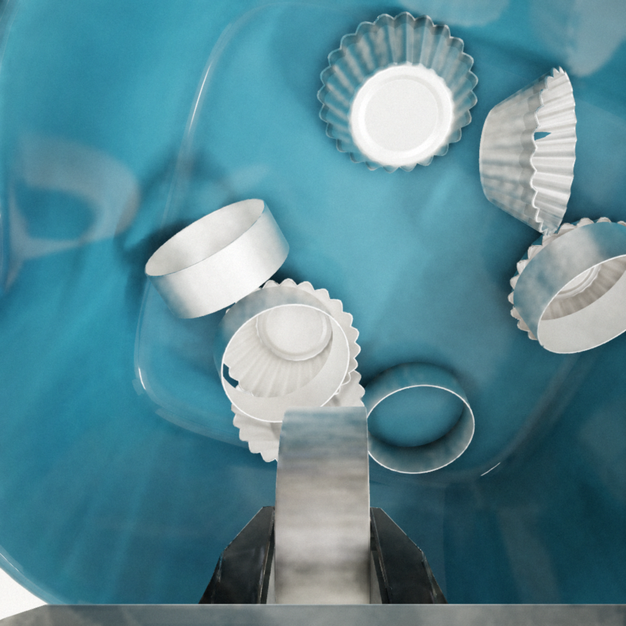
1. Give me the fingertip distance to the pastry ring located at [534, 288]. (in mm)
124mm.
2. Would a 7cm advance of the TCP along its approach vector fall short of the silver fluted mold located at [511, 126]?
Yes
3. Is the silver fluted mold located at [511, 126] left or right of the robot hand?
Right, I think.
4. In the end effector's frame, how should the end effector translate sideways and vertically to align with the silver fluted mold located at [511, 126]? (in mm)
Shift 59mm to the right and 51mm up.
